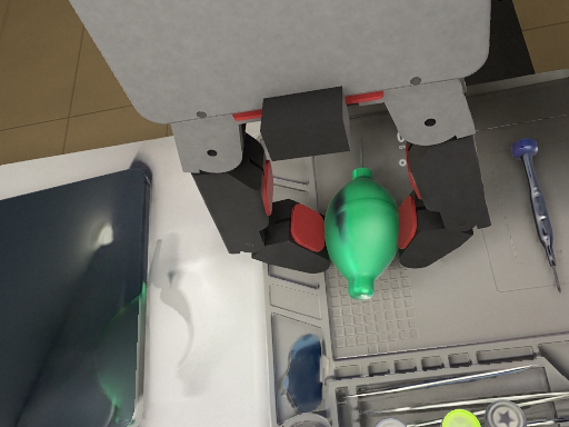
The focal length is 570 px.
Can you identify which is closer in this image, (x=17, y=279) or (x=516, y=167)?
(x=516, y=167)

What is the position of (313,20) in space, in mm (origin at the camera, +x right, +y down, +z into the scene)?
(13, -84, 249)

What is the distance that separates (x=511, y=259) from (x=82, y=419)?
1.160ft

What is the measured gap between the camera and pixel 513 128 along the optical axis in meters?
0.484

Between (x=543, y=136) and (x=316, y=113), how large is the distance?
28.6 centimetres

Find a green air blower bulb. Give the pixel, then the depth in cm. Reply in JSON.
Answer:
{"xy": [365, 221], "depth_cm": 39.9}

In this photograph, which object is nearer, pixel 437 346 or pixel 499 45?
pixel 437 346

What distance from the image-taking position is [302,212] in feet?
1.367

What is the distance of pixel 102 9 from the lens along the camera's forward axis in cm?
25.0

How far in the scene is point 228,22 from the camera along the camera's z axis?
0.252m

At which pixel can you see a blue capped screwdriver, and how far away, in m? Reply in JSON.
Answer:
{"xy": [529, 149], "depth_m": 0.453}

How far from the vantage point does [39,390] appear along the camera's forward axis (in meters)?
0.466

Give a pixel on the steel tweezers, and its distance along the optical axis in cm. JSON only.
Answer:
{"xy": [566, 395], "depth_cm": 37.3}

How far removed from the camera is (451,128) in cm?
30.1

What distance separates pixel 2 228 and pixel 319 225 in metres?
0.324

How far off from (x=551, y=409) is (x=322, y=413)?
0.507ft

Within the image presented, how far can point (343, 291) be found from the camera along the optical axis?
45.5cm

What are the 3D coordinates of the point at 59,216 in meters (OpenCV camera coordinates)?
(-0.213, 0.003, 0.542)

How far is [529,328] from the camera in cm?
41.0

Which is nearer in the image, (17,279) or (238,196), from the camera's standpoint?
(238,196)
